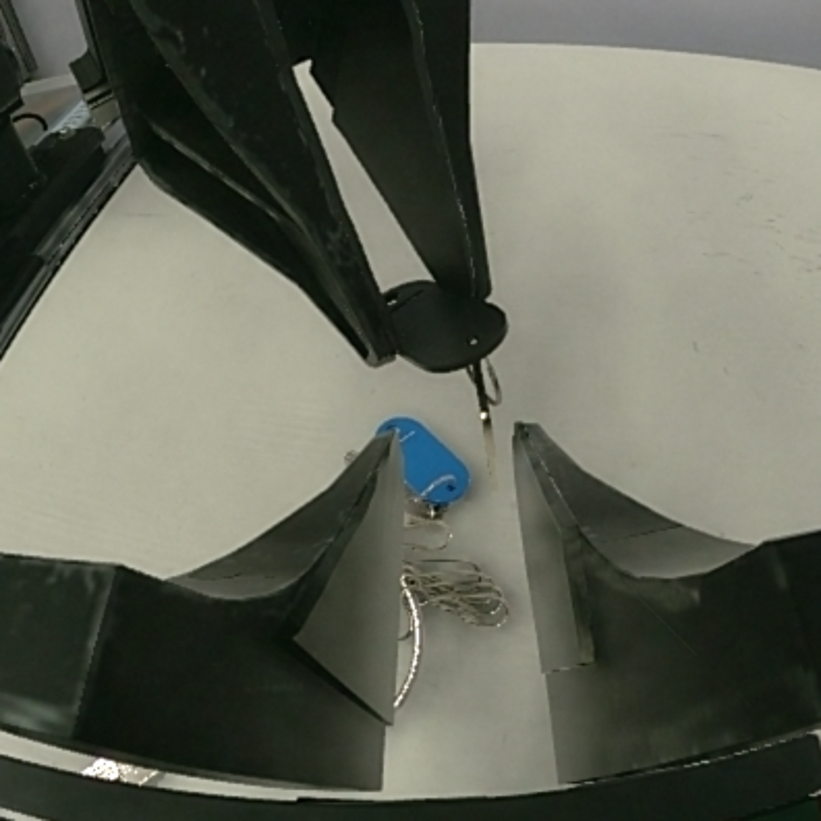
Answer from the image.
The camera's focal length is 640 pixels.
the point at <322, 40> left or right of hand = Left.
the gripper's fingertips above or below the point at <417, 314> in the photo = Below.
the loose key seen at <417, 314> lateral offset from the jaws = 0.8 cm left.
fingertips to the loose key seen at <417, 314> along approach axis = 2.5 cm.
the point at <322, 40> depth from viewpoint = 14.4 cm.
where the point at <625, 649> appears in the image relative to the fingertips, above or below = Below.
